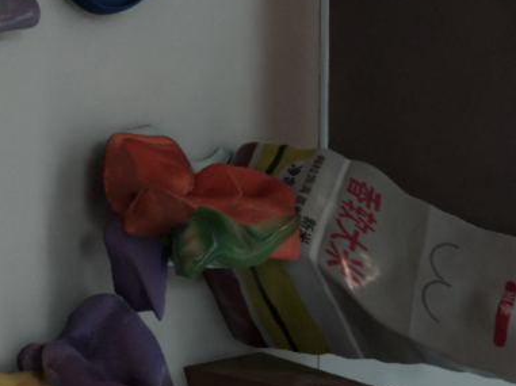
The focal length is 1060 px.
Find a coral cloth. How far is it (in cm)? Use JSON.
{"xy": [161, 202], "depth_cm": 90.7}
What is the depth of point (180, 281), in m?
1.047
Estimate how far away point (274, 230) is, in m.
0.935
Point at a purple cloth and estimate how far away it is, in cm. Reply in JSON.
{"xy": [110, 373], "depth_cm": 90.6}
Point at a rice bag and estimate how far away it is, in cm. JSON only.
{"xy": [447, 295], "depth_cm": 93.6}
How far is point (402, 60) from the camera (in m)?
1.110
